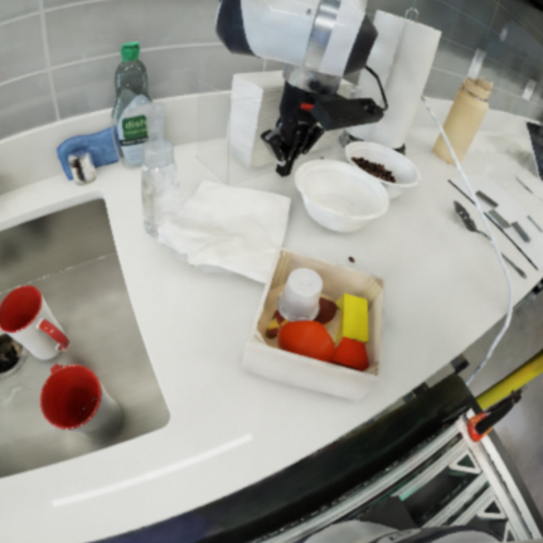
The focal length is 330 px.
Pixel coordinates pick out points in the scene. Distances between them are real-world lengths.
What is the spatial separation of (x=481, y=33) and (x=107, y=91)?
3.579 feet

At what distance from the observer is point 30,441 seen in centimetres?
36.8

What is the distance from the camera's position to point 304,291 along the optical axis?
34.1cm

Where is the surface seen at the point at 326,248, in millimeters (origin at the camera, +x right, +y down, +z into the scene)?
(81, -33, 476)

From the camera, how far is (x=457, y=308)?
1.450 ft

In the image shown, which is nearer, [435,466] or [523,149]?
[435,466]

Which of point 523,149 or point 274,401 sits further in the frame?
point 523,149

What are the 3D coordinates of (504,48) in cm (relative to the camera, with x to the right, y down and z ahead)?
(85.6, -82.6, 80.4)

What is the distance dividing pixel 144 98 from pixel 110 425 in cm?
50.0

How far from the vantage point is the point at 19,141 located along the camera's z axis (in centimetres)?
42.4

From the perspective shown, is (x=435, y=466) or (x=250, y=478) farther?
(x=435, y=466)

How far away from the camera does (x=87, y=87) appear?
1.452 ft

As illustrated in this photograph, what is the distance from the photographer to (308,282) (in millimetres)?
351

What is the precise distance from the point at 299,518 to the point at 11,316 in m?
0.513

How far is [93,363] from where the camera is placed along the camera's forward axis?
476 millimetres

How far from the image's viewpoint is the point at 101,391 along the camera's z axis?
34.7 cm

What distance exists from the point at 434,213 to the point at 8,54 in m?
0.809
